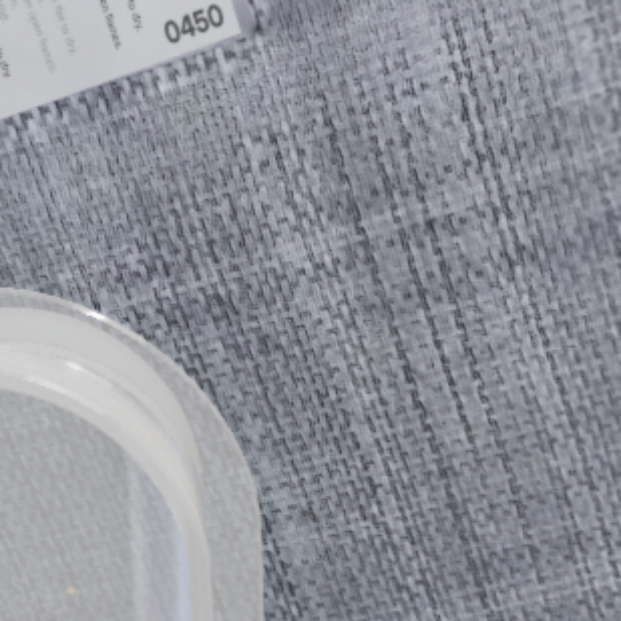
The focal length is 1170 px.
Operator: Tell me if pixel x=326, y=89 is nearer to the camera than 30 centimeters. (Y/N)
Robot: Y
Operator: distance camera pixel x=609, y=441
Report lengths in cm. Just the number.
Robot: 18.7
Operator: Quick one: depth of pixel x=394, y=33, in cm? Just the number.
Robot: 16.8
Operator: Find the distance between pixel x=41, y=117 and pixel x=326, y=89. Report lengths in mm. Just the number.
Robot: 42
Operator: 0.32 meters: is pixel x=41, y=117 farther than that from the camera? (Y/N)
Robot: N
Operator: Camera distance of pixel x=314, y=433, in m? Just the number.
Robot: 0.187
